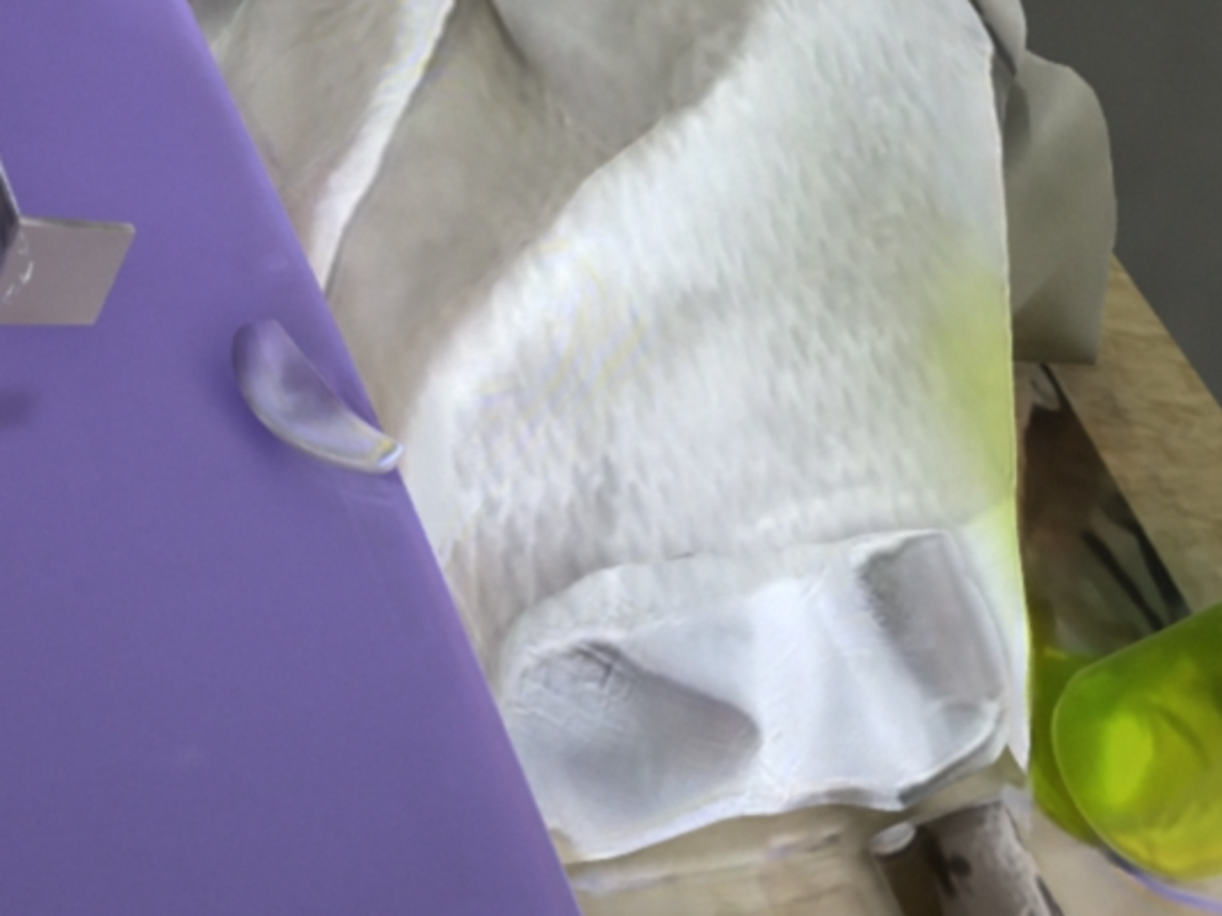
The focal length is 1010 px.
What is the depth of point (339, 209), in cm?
29.2
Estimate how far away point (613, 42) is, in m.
0.316
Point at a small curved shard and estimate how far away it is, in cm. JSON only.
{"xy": [266, 350], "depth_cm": 16.4}
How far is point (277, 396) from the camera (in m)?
0.160
